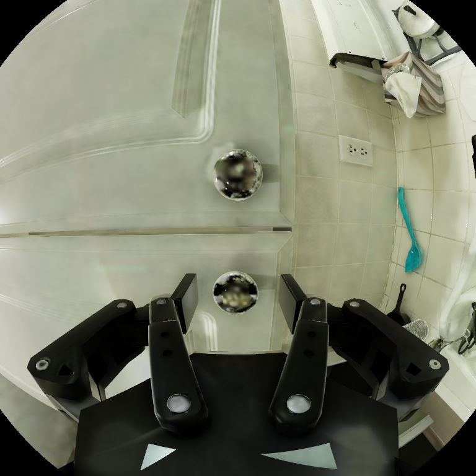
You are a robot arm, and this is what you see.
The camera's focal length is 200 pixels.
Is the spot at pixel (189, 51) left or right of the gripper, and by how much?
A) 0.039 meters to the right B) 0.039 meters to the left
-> B)
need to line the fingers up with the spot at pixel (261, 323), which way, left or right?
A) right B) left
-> A)
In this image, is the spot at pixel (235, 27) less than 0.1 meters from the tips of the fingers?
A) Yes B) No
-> B)
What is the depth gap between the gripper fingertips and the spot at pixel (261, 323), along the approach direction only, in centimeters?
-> 1.2 centimeters.
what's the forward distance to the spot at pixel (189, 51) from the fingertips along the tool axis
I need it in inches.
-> 0.5 inches.
